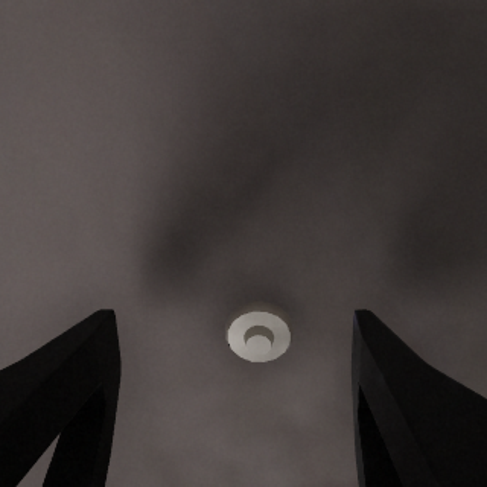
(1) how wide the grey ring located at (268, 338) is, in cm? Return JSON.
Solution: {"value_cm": 1.3}
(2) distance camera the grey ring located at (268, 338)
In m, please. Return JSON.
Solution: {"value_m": 0.169}
